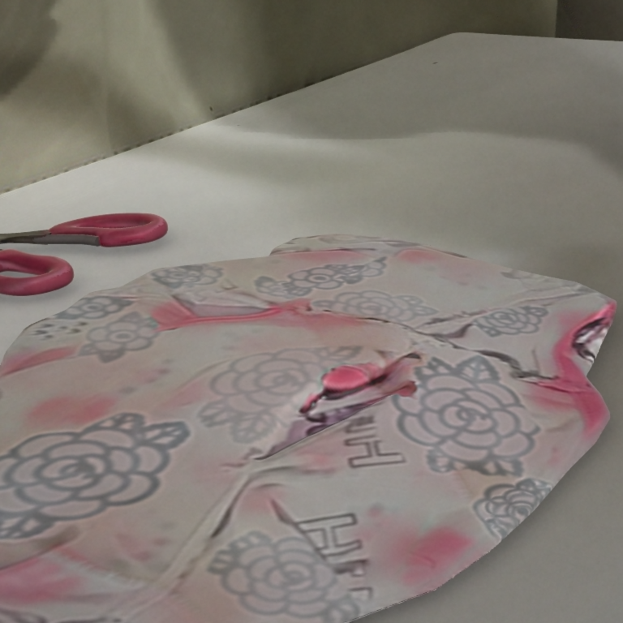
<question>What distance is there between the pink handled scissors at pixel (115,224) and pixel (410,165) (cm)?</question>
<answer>15.5 centimetres</answer>
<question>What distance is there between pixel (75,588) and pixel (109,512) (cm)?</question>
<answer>3.0 centimetres</answer>
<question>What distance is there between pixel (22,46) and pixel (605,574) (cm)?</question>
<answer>45.4 centimetres</answer>
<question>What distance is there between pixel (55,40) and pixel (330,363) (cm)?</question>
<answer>35.0 centimetres</answer>
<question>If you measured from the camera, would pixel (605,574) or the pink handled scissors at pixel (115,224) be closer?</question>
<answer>pixel (605,574)</answer>
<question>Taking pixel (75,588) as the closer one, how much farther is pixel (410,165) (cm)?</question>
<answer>33.4 centimetres</answer>
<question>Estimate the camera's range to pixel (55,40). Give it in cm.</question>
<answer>66.0 centimetres</answer>
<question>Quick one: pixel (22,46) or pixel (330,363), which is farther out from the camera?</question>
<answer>pixel (22,46)</answer>
